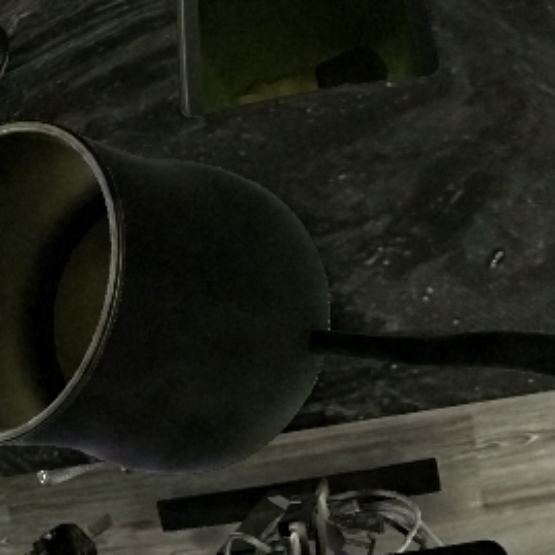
the black kettle near <137, 345> ↔ pixel <553, 372> distance - 9.7 cm.
pixel <178, 184> ↔ pixel <510, 494> distance - 109.7 cm.
pixel <545, 190> ↔ pixel <139, 246> distance - 21.6 cm.
pixel <287, 289> ↔ pixel <54, 388> distance - 12.9 cm.
